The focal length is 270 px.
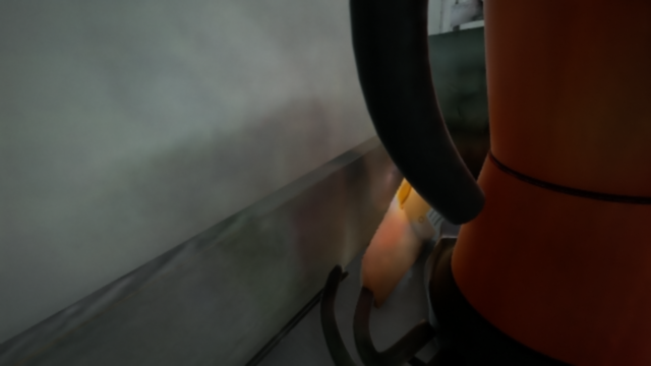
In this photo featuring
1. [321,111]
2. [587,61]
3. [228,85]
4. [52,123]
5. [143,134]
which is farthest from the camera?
[321,111]

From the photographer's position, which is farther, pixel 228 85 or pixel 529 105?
pixel 228 85

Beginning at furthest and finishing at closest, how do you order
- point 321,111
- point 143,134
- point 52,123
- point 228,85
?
point 321,111
point 228,85
point 143,134
point 52,123

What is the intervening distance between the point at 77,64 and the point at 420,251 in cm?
26.0

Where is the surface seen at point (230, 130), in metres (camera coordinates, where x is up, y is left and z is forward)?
(0.030, 0.055, 0.154)

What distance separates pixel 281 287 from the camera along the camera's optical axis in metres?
0.19

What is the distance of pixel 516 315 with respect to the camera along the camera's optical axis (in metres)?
0.12

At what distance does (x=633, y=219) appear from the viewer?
90mm

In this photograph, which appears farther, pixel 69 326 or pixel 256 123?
pixel 256 123

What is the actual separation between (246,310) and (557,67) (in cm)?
19.0

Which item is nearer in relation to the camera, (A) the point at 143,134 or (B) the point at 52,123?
(B) the point at 52,123

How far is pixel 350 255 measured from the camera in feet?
0.82

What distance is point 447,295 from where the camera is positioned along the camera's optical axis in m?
0.16

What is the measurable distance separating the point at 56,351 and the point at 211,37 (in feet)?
0.49

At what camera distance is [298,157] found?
0.648ft

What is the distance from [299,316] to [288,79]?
171 millimetres

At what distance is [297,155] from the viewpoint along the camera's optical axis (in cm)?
19.6

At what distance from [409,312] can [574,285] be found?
11.6cm

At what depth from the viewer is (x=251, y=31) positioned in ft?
0.49

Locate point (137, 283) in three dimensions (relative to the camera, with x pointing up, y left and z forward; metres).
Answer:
(-0.046, 0.087, 0.123)

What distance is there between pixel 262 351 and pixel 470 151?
26.1 centimetres

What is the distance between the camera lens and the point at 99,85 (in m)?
0.11

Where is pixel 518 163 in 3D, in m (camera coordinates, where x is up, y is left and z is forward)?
(0.008, -0.080, 0.110)
